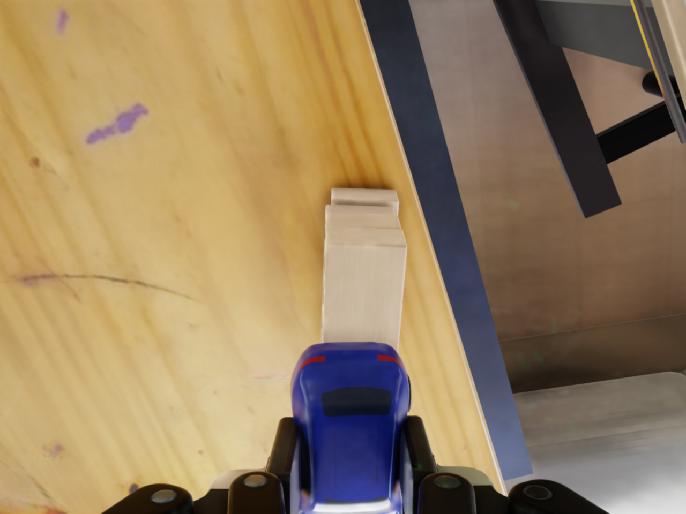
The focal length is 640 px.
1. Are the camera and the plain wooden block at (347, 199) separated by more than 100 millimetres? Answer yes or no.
yes
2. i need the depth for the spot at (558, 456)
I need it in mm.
1048 millimetres
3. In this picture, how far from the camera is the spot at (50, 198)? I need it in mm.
251 millimetres
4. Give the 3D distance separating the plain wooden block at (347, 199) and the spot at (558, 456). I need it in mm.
947 millimetres
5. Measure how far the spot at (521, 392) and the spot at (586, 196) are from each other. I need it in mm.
379 millimetres
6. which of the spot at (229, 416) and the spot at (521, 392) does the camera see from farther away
the spot at (521, 392)
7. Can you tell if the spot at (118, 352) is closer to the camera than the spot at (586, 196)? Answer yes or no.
yes
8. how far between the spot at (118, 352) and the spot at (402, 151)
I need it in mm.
148 millimetres
